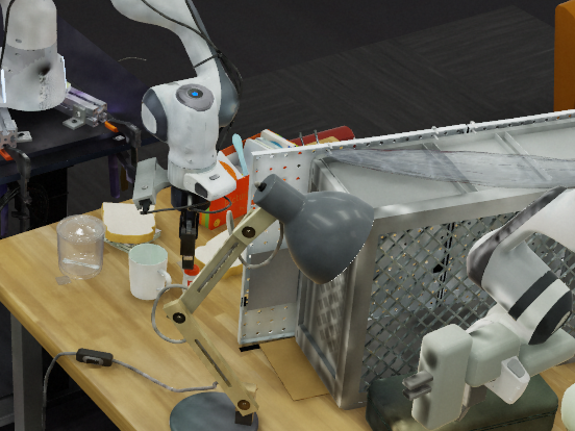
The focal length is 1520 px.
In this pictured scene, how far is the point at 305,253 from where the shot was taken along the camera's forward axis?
2295mm

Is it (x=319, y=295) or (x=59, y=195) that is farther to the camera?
(x=59, y=195)

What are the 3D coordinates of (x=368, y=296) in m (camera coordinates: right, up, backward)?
(0.134, -0.134, -2.518)

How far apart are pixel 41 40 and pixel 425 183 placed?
103.3 cm

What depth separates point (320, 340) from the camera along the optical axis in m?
2.703

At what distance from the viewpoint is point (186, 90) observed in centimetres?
269.0

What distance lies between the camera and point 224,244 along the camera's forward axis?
2.375m

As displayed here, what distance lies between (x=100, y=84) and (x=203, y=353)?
1196 mm

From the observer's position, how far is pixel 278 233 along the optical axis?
2.671 m

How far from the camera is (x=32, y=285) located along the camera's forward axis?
288.8 cm

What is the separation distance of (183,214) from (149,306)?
19.9 centimetres

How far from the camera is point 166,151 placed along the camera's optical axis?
4.796 meters

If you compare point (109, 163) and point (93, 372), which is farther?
point (109, 163)

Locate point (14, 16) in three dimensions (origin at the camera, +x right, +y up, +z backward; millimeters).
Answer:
(-566, 413, -3161)

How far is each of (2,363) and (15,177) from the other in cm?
84.1

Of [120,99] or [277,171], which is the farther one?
[120,99]

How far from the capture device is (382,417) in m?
2.546
